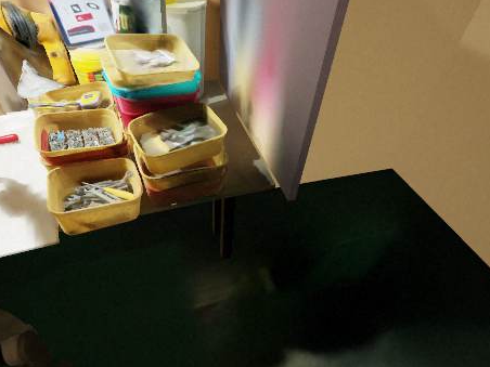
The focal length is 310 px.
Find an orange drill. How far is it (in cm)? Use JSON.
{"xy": [41, 30], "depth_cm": 91.9}
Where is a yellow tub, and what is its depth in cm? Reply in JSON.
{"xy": [55, 193], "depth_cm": 76.2}
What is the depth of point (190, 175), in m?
0.729
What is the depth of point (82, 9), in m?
0.885
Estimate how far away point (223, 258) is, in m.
1.542
